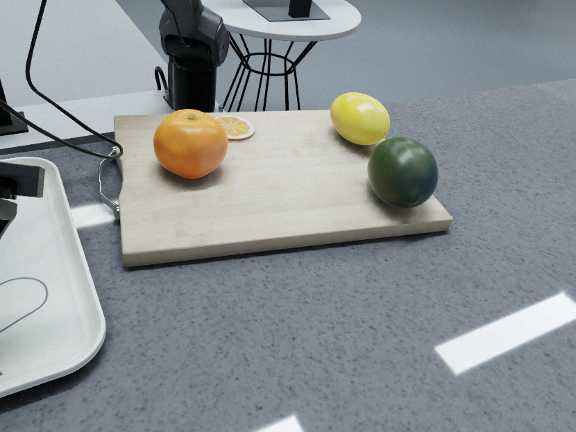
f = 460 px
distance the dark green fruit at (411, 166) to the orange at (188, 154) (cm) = 20.8
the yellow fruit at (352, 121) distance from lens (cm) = 53.1
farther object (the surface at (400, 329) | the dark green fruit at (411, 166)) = dark green fruit at (411, 166)
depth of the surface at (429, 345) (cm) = 37.1
